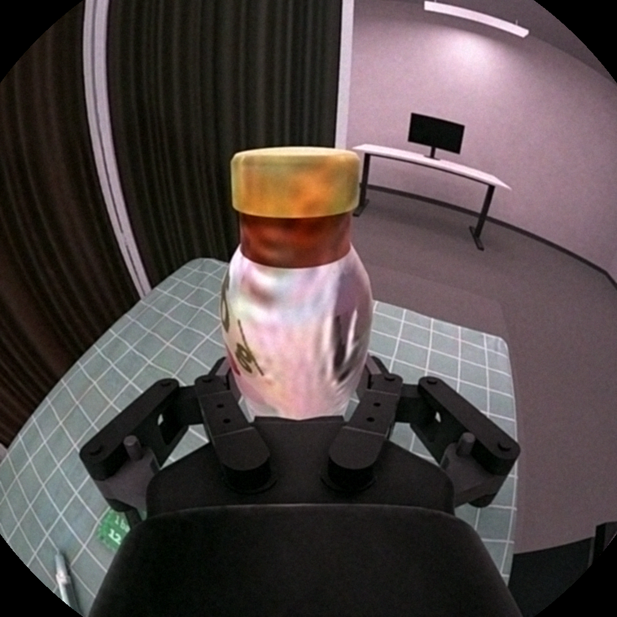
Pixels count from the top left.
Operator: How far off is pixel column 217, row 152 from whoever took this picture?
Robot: 52.4cm
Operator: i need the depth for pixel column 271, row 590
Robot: 1.4cm
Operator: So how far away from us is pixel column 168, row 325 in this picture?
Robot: 35.3cm
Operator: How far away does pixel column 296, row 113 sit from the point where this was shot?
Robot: 50.7cm
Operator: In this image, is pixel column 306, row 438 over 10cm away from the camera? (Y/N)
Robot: N
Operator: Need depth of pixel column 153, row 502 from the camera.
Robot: 4.3cm
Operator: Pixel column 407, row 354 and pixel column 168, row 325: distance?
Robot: 34.1cm
